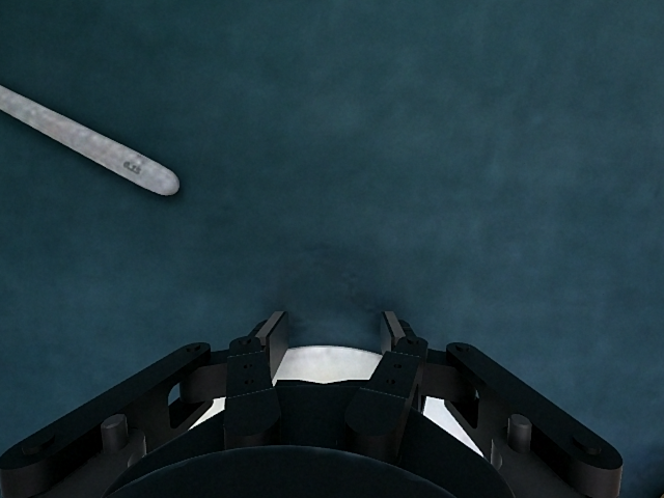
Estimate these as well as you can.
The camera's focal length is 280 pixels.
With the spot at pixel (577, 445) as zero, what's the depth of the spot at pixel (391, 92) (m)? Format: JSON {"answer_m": 0.092}
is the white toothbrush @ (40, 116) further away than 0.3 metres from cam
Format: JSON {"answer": false}
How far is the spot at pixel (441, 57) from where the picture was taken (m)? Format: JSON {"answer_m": 0.147}
